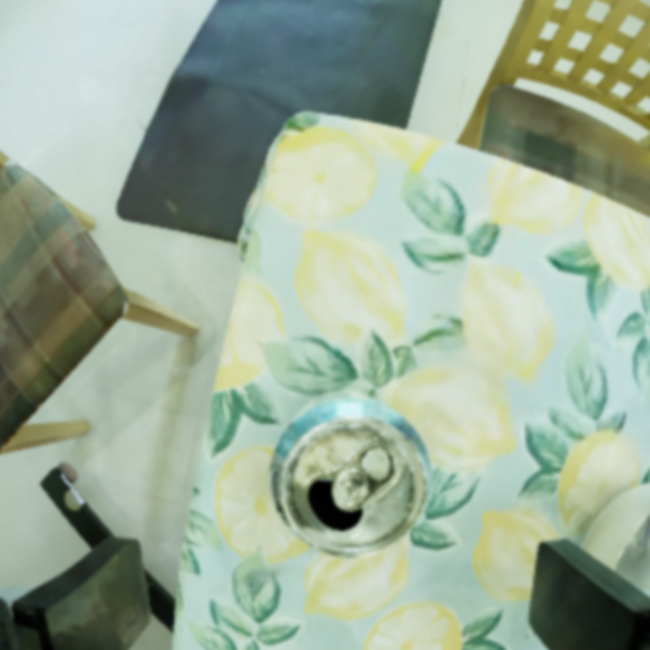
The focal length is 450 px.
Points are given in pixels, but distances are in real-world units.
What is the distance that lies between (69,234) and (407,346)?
0.58 meters

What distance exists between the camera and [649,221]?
288mm

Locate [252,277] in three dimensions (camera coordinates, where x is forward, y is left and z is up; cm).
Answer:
(28.6, 4.7, 3.1)

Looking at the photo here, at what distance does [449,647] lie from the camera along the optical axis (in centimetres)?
25.4

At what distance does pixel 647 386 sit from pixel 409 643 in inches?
10.21

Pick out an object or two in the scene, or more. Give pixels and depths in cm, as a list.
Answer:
- soda can [361, 486]: 15.7 cm
- wooden chair [23, 271]: 59.9 cm

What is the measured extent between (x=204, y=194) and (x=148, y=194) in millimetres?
155

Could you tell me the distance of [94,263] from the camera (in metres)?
0.61

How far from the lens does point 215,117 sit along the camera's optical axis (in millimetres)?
1099

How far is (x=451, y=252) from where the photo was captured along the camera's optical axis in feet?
0.93

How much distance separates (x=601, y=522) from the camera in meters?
0.24

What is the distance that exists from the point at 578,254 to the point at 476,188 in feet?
0.29

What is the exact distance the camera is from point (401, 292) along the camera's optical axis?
283mm

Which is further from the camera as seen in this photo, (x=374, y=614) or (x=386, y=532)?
(x=374, y=614)

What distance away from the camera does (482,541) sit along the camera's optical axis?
0.26m

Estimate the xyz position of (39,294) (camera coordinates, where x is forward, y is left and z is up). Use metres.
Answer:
(0.593, 0.438, 0.058)

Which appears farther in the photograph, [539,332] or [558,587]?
[539,332]

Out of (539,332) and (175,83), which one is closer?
(539,332)
